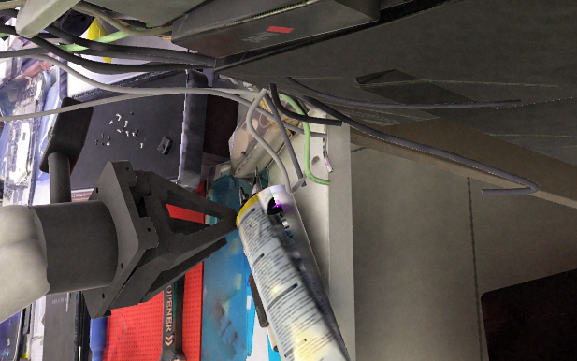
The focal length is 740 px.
Question: How far into the scene is the glue tube near column 275, row 254, counting from the camera? Round it. Tell me briefly.
Answer: Its depth is about 48 centimetres.

Question: is the flat black box near column 231, row 27 further away than 20 centimetres from cam
Write 1 for yes and 0 for no.
Answer: 1

Question: Depth of pixel column 150, row 250 minus depth of pixel column 467, row 32? Round it. Tell me briefly.
Answer: It's 13 centimetres farther away.

Question: Which is the more faraway one, pixel column 450, row 28 or pixel column 464, row 223? Tell me briefly.
Answer: My answer is pixel column 464, row 223.

Question: distance camera pixel column 531, row 262
Round it. Tell me briefly.
Answer: Depth: 123 centimetres.

Question: Report the depth value at pixel column 567, row 213. Round it. Tell me briefly.
Answer: Maybe 120 centimetres.

Question: Distance of pixel column 431, row 85 from camera < 60 centimetres? Write 1 for yes and 0 for no.
Answer: 1

